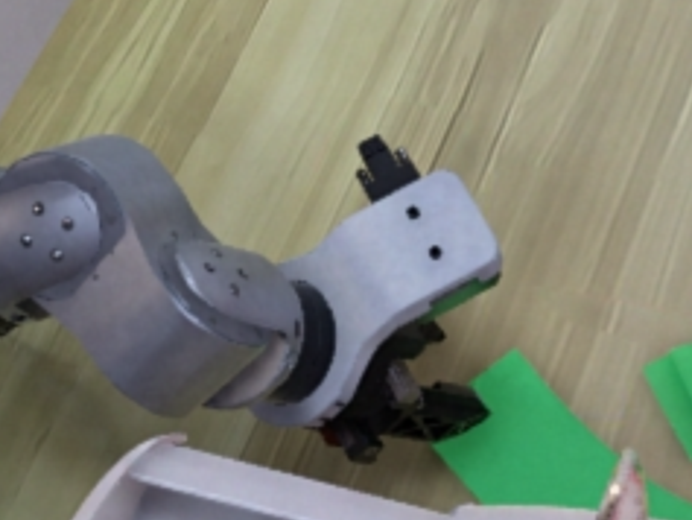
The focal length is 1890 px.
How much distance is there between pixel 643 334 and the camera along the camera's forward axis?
86.3 centimetres

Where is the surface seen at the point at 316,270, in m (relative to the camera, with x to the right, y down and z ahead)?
(-0.011, 0.004, 0.746)

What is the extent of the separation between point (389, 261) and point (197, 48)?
28.2 cm

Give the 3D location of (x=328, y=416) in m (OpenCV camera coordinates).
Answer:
(-0.007, 0.061, 0.739)

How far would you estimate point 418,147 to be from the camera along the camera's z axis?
928mm

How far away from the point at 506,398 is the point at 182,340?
0.728 ft

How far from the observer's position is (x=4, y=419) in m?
0.87

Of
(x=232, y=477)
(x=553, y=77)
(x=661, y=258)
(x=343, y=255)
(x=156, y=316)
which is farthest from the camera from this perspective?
(x=553, y=77)

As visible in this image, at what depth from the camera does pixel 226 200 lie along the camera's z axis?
0.92 metres

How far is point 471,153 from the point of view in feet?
3.03

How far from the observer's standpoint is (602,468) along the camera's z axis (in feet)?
2.71

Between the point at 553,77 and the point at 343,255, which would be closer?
the point at 343,255

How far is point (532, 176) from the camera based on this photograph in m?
0.91

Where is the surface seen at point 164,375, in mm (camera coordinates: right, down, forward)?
(-64, 41, 678)

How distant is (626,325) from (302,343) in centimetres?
20.7

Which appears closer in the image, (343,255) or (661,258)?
(343,255)

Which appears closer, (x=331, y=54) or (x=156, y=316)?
(x=156, y=316)

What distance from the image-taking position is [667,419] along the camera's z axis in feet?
2.76

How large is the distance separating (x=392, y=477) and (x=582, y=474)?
0.08 metres

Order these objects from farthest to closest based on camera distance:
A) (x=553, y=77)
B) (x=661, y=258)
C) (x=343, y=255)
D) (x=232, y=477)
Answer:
(x=553, y=77) → (x=661, y=258) → (x=343, y=255) → (x=232, y=477)

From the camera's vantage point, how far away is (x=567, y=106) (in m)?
0.93

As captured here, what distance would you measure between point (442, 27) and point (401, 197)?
0.25 metres

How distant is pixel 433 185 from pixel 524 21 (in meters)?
0.25
